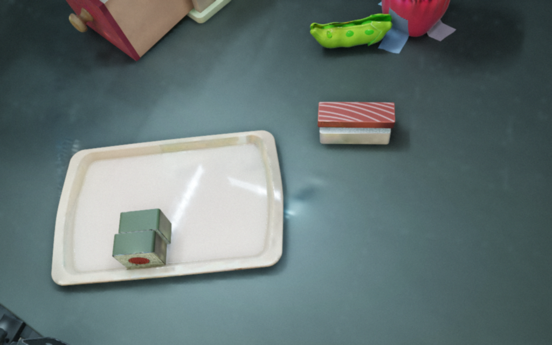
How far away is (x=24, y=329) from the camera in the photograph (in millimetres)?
448

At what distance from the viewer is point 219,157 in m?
0.510

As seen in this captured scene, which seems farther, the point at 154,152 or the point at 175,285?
the point at 154,152

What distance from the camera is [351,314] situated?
1.382 ft

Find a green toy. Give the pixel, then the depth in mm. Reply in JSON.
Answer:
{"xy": [373, 31], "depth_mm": 540}

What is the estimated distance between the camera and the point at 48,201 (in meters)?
0.510

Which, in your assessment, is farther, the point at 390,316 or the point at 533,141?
the point at 533,141

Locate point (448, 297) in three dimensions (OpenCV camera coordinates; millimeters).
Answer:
(147, 107, 419)

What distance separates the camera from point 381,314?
41.8 cm

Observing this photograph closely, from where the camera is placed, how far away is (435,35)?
55.8cm

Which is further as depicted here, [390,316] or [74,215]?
[74,215]

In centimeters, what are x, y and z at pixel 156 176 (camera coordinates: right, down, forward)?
(-12.4, 0.4, 50.7)

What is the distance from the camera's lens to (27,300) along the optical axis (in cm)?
46.0

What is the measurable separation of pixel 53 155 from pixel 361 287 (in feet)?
1.170

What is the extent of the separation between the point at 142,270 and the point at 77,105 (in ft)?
0.758

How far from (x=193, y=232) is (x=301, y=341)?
0.144m

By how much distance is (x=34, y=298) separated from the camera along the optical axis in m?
0.460

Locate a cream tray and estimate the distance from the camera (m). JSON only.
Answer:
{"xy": [203, 203], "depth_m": 0.486}

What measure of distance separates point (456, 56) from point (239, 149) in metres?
0.260
